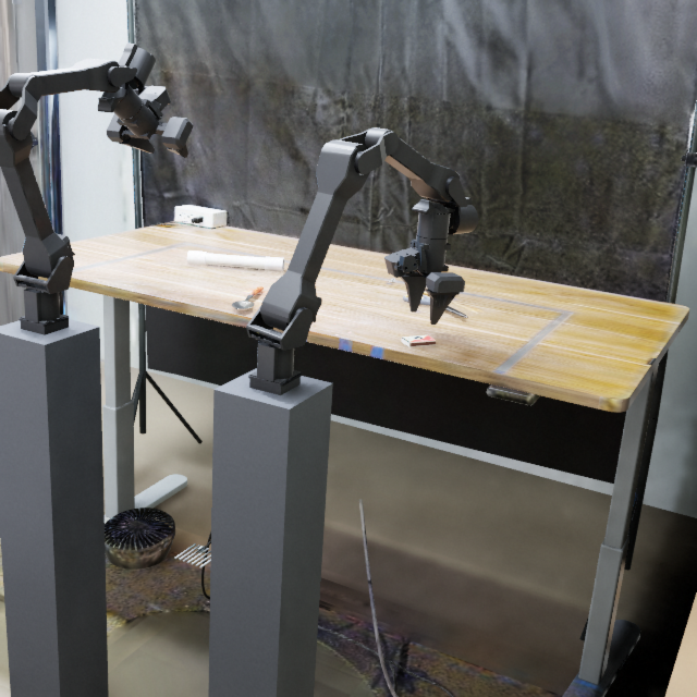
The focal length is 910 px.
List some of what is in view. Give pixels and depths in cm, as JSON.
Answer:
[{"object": "white tube", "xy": [195, 258], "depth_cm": 220.8}, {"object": "white power outlet box", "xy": [209, 220], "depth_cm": 264.1}, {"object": "floor fan", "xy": [149, 534], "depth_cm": 258.9}]

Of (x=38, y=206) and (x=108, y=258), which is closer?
(x=38, y=206)

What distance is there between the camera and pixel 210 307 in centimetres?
188.4

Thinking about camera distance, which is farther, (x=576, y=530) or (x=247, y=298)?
(x=576, y=530)

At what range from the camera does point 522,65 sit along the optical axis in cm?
224.0

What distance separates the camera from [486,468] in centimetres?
326.4

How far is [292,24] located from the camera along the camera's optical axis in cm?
245.0

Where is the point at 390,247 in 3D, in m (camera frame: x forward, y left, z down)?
(2.479, -0.114, -0.273)

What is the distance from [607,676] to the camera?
2.15m

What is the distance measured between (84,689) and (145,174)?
59.48 inches

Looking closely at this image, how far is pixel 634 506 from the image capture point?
233.3 cm

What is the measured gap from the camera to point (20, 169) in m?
1.54

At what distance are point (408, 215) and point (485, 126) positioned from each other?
0.30 metres

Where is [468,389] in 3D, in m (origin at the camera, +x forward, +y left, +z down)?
(2.472, -0.325, 0.110)

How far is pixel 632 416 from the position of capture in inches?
75.62

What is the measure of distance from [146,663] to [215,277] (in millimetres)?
919

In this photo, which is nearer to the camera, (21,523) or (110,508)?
(21,523)

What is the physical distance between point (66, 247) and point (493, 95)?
3.799 ft
